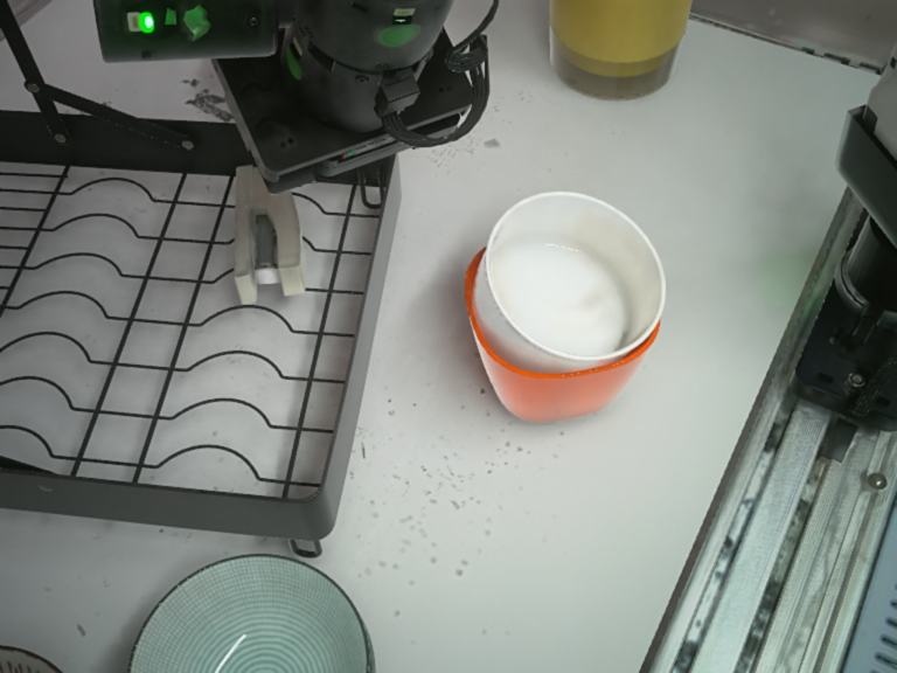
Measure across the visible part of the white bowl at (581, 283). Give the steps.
True size ~ 11.1 cm
Edge pixels: (473, 282), (665, 282)
Size in the image = 665 - 473 = 192 px
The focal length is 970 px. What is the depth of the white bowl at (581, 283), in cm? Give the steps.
Distance from the camera = focal length * true size / size in the image = 970 * 11.1 / 192 = 56.1 cm
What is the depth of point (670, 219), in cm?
71.2
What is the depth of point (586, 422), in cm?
61.3
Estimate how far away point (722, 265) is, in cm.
68.5
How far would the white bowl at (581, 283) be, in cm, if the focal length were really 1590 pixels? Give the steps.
Distance from the camera = focal length * true size / size in the image = 1590 * 11.1 / 192 = 91.9 cm
